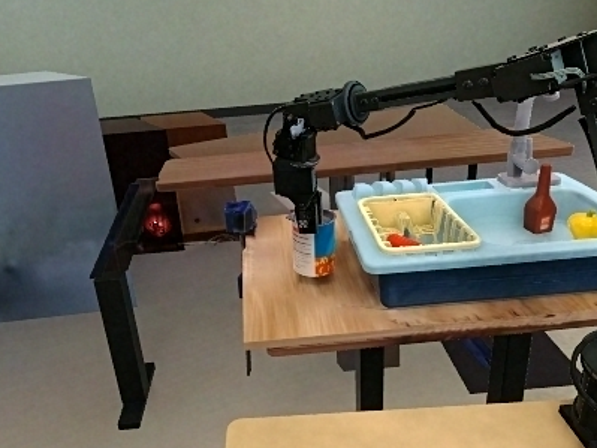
* **the blue clamp at (240,224) observed depth:** 844 mm
* **estimated depth of the blue can at (320,250):** 716 mm
* **the yellow dish rack at (376,209) z-depth:** 800 mm
* **3D distance between the blue clamp at (240,224) and point (410,243):** 282 mm
